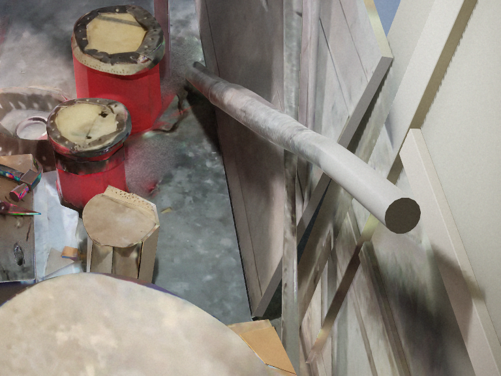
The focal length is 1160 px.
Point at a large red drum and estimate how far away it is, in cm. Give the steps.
Position in the image: (107, 44)
Endpoints: (74, 70), (159, 70)
Span in pixels = 159 − 74 = 85 px
True span ≈ 21.5 cm
Depth = focal length × true span ÷ span in pixels = 1160 × 21.5 ÷ 85 = 293.4 cm
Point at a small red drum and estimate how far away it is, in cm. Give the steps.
Position in the image: (96, 132)
Endpoints: (54, 158), (125, 158)
Span in pixels = 125 − 54 = 71 px
True span ≈ 16.7 cm
Depth = focal length × true span ÷ span in pixels = 1160 × 16.7 ÷ 71 = 272.8 cm
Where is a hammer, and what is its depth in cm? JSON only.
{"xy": [17, 193], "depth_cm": 270.6}
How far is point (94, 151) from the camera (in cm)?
264.9
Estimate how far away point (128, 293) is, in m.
1.93
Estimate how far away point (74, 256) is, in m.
2.71
